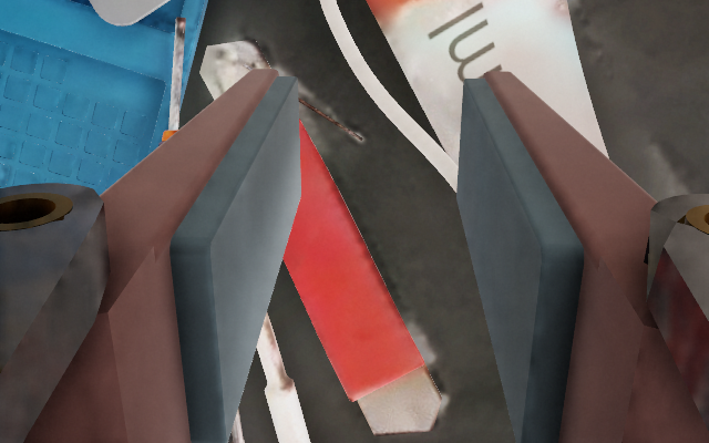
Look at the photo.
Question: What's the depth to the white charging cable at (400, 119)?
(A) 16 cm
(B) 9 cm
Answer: A

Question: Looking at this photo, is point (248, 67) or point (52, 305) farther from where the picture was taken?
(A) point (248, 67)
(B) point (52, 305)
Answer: A

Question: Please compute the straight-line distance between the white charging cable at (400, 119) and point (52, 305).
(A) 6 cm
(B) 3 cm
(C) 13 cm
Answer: C

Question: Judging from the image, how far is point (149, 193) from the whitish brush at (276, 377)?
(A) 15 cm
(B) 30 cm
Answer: A

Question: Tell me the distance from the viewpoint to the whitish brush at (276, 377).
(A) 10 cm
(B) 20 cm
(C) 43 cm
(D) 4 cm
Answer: B

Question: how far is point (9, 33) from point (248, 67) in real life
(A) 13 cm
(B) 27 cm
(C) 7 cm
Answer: C

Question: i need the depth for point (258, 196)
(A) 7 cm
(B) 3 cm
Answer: A

